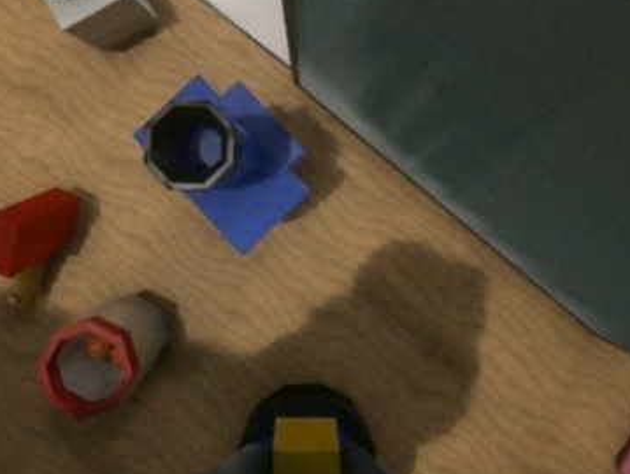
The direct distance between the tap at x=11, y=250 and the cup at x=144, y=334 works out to 6.3 cm.
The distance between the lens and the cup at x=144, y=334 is 16.4 cm.
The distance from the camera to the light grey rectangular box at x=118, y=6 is 13.0 cm.
